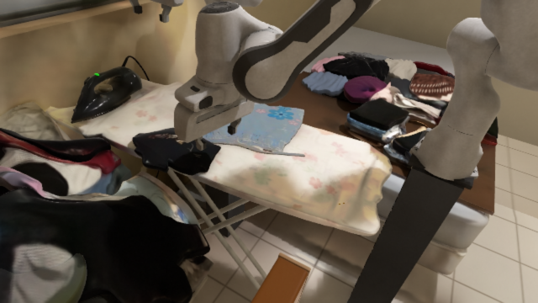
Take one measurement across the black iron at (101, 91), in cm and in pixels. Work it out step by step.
Real size ≈ 11.6 cm
Edge pixels: (93, 75), (111, 110)
Apparent size = √((111 − 93)² + (110 − 75)²) = 39 px
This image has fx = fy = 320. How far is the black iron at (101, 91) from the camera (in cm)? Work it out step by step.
Distance from the camera = focal length × real size ÷ apparent size = 320 × 11.6 ÷ 39 = 95.2 cm
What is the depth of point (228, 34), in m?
0.564
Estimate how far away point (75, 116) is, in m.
0.963
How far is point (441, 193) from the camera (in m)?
0.914
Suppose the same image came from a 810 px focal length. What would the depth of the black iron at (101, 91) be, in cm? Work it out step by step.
Distance from the camera = focal length × real size ÷ apparent size = 810 × 11.6 ÷ 39 = 240.9 cm
